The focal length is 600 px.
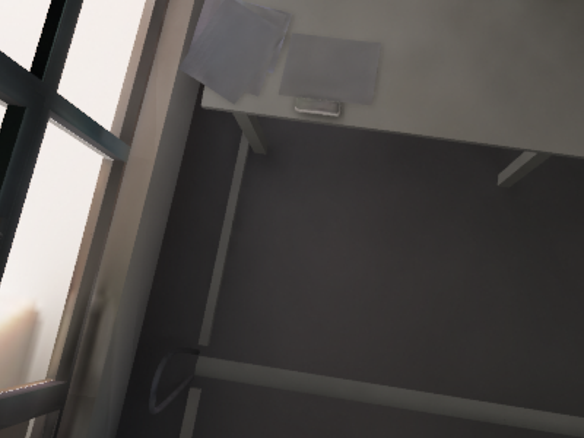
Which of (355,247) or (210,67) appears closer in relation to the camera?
(210,67)

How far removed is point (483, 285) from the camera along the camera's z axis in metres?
2.41

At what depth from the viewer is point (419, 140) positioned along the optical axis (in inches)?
99.52

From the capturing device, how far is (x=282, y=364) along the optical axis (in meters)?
2.44

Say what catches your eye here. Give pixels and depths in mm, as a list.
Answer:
- single paper sheet (355, 79): 1837 mm

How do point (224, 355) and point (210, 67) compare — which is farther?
point (224, 355)

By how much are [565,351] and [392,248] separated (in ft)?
2.66

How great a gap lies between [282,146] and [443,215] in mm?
737

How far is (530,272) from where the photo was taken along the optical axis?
2404 mm

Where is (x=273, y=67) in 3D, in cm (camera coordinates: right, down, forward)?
(-5.6, -46.7, 186.4)

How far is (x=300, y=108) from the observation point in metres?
1.82

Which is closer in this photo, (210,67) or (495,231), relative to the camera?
(210,67)

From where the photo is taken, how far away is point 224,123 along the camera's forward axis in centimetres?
261.1

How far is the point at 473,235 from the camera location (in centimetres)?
244.7

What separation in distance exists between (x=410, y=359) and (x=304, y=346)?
426 mm

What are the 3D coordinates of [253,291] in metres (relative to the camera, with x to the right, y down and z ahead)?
(-0.149, 0.288, 2.492)

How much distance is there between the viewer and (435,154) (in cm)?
251.3

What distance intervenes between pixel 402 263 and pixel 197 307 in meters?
0.83
